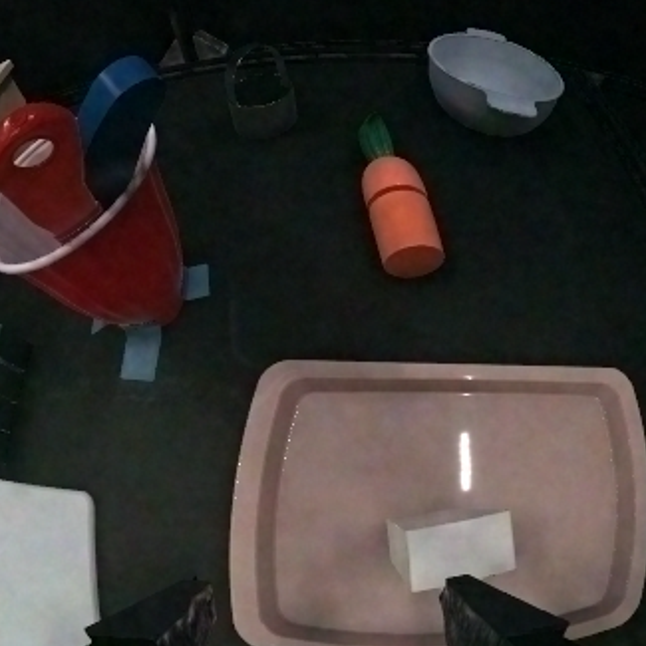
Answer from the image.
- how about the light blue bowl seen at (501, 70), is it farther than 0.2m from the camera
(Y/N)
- Y
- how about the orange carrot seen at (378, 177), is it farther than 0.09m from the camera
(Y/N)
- Y
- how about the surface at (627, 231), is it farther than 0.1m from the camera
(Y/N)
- Y
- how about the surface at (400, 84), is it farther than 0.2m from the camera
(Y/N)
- Y
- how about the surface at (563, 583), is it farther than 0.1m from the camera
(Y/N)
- Y
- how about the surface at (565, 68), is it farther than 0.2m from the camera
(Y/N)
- Y
